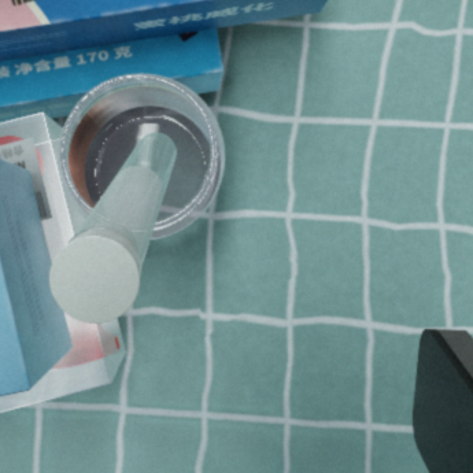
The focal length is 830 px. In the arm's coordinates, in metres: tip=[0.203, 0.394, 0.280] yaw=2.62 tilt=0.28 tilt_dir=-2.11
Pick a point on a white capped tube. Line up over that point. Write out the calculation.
White capped tube: pixel (121, 203)
Where the gripper would land: (181, 277)
Offset right in the image ≈ -0.017 m
Offset up in the image ≈ 0.029 m
Image right, in the arm's axes = (cos(yaw), sin(yaw)) = (cos(2.62), sin(2.62)) = (-0.867, 0.498)
Image up, in the arm's axes = (-sin(yaw), cos(yaw)) = (-0.498, -0.867)
Move = offset right × image right + offset up × image up = -0.017 × (-0.867, 0.498) + 0.029 × (-0.498, -0.867) = (0.000, -0.034) m
Goal = tip + move = (0.203, 0.394) + (0.000, -0.034) = (0.203, 0.360) m
Distance to move = √(0.000² + (-0.034)²) = 0.034 m
Lined up before moving (within 0.02 m)? 0.034 ≥ 0.02, so no
